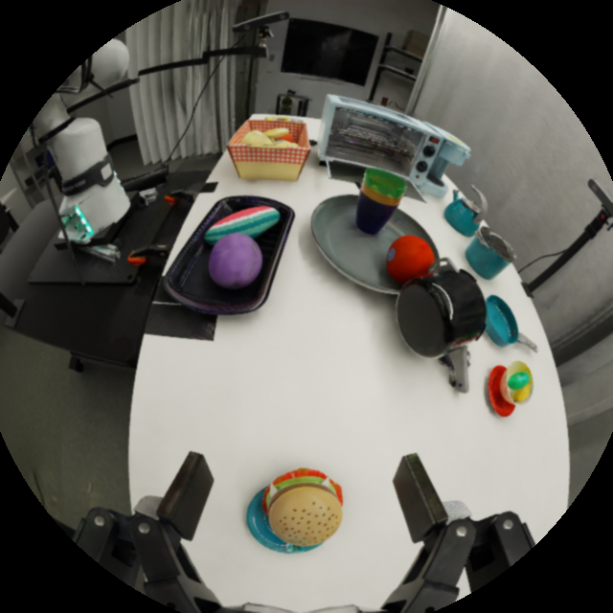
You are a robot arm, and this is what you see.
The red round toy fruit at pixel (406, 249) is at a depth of 0.314m.
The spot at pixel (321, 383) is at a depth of 0.265m.
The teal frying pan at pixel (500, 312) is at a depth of 0.380m.
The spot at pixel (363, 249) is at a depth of 0.390m.
